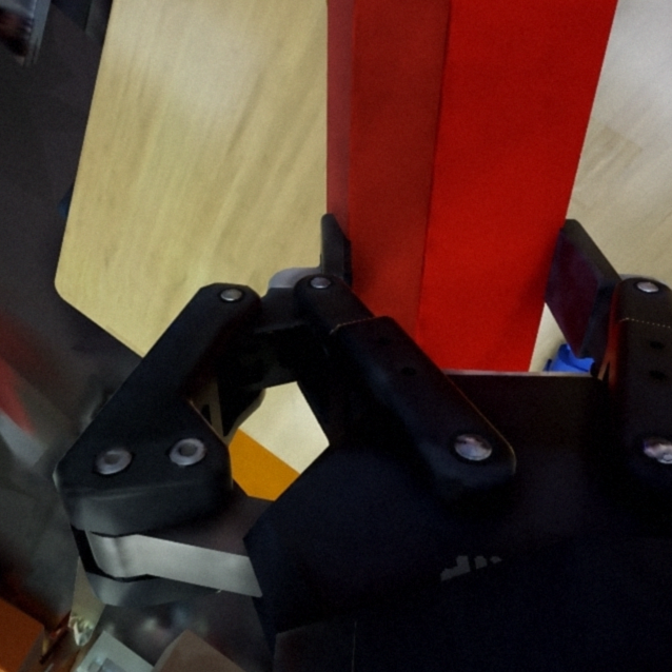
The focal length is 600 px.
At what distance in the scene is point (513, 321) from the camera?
173 millimetres

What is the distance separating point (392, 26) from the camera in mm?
125

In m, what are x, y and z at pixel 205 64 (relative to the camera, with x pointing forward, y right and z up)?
(0.457, -0.099, 0.207)

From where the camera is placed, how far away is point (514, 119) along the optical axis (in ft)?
0.458

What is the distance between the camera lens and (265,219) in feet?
1.687

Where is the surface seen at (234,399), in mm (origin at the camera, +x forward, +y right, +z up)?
(129, -22, -14)

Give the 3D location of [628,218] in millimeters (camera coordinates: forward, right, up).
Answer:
(397, 194, 78)

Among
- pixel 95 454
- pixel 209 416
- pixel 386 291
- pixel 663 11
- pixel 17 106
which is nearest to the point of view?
pixel 95 454

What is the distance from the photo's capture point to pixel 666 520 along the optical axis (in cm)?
7.8

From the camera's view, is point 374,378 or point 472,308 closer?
point 374,378

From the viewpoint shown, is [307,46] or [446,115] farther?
[307,46]

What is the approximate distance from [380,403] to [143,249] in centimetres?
54.6

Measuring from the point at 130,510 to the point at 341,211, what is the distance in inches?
3.77

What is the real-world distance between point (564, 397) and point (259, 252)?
0.457m

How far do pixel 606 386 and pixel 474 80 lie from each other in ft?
0.240

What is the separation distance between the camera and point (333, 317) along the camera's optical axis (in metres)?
0.115

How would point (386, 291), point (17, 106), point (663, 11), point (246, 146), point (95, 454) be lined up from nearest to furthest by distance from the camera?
point (95, 454) → point (386, 291) → point (663, 11) → point (246, 146) → point (17, 106)

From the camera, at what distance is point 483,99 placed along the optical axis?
136 millimetres

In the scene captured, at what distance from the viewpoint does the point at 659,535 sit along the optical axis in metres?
0.076

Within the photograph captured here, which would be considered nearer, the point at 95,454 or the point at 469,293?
the point at 95,454

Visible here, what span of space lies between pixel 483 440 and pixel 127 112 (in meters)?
0.514

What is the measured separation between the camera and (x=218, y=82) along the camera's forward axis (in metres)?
0.461

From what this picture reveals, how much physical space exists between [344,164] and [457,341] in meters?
0.061
